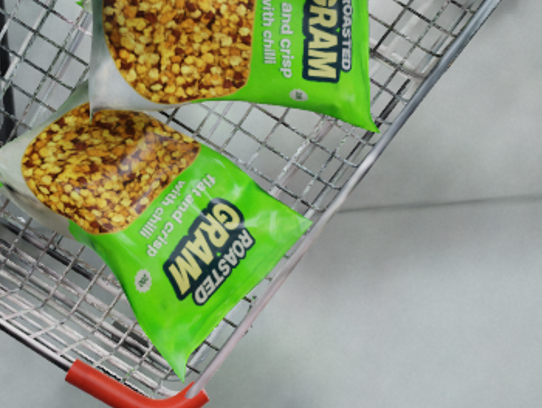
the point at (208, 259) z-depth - 1.93 m
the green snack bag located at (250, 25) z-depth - 1.91 m
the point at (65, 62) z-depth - 2.33 m
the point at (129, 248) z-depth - 1.91 m
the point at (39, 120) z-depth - 2.33 m
